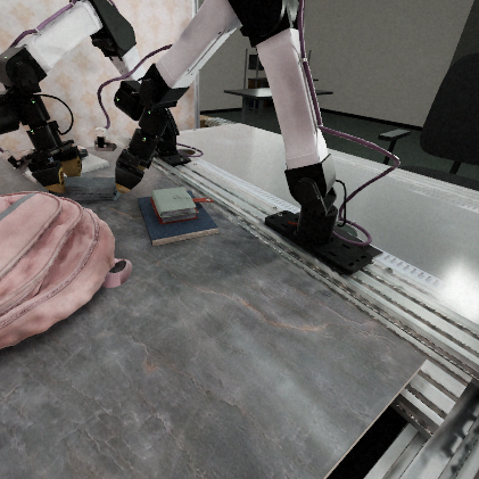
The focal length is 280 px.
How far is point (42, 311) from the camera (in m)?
0.330
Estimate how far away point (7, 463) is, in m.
0.239
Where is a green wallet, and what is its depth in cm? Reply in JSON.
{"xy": [164, 204], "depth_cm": 55.9}
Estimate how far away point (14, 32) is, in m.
0.861
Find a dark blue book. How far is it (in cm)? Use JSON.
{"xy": [156, 239], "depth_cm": 50.7}
